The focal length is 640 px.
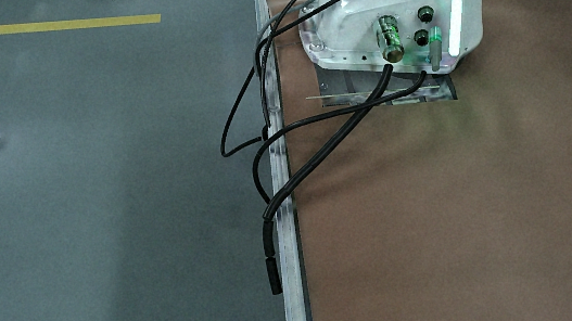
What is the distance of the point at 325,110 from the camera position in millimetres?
717

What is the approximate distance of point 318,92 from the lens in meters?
0.72

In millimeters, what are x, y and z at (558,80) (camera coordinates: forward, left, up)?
(753, -323, 94)

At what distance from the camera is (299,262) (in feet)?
1.93

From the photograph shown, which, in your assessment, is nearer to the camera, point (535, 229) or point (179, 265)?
point (535, 229)

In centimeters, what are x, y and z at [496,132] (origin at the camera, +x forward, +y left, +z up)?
(69.4, -23.0, 3.0)

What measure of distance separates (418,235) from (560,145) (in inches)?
8.06

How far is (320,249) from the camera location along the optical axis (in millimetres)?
591

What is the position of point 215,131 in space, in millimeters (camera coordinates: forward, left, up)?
(1792, 199, 81)

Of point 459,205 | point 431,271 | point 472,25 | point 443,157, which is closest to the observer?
point 431,271

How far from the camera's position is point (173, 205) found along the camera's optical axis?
63.25 inches

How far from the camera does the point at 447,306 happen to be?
1.792 ft

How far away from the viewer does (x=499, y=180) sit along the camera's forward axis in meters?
0.65

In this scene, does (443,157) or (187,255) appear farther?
(187,255)

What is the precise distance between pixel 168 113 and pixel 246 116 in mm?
230

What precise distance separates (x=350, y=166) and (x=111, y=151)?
121.4cm

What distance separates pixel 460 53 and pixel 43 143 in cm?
136.3

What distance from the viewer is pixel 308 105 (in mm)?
720

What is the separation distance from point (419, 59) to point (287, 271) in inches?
11.91

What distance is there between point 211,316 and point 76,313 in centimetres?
29.8

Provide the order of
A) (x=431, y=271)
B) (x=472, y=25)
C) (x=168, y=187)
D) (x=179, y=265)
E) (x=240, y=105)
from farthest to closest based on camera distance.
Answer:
(x=240, y=105), (x=168, y=187), (x=179, y=265), (x=472, y=25), (x=431, y=271)

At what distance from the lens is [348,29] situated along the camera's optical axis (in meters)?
0.72
